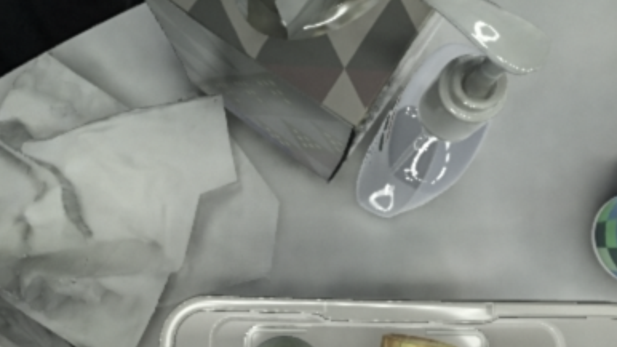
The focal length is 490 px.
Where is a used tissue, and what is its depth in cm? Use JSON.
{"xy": [103, 208], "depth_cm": 30.0}
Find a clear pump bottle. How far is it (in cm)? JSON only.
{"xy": [421, 162], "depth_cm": 21.2}
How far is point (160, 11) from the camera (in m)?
0.223
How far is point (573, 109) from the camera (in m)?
0.322
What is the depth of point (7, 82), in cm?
32.9
